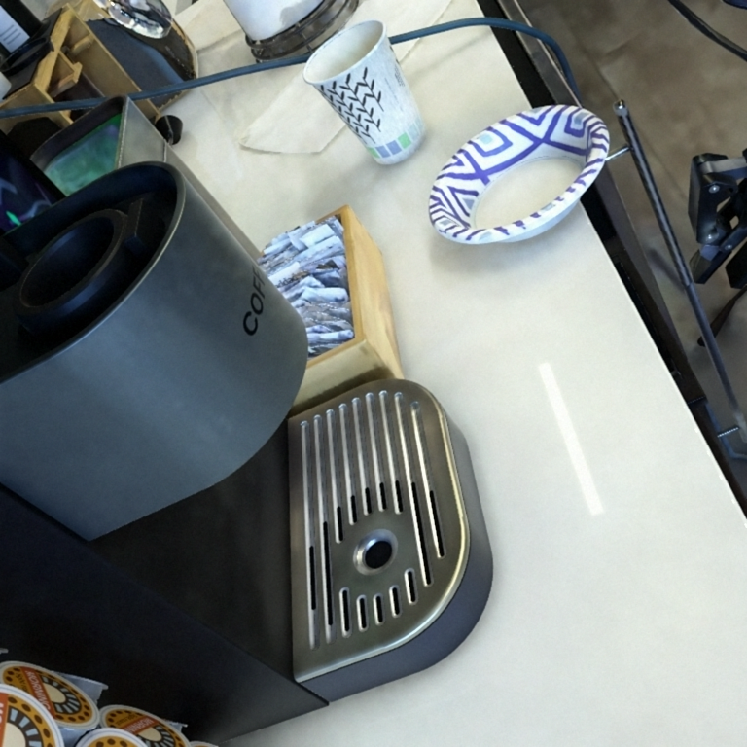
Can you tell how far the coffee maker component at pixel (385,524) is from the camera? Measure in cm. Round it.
51

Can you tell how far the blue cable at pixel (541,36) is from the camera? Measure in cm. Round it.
92

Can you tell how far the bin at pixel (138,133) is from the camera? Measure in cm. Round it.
68

